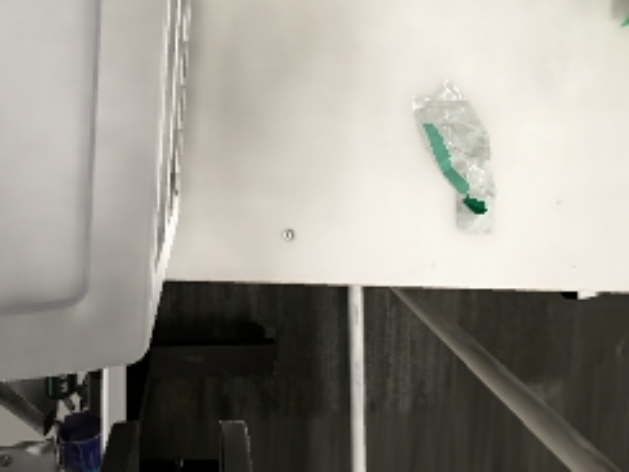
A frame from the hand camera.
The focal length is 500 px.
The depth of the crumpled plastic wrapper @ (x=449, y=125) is 33 centimetres.
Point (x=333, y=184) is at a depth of 34 centimetres.
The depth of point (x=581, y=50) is 35 centimetres.
